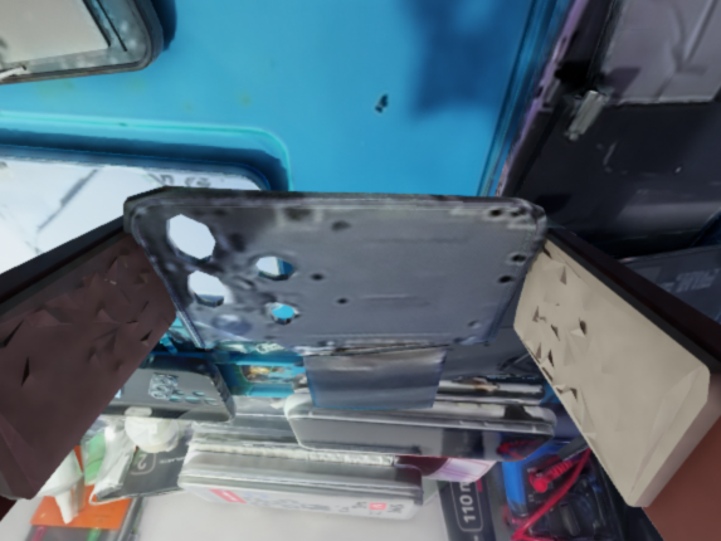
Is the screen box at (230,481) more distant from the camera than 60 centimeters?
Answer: No.
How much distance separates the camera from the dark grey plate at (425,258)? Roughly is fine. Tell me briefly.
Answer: 7 centimeters, roughly.
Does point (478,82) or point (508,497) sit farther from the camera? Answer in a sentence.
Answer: Point (508,497) sits farther back.
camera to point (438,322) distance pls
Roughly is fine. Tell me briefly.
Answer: Around 9 centimeters.
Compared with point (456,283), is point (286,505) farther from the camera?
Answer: Yes.
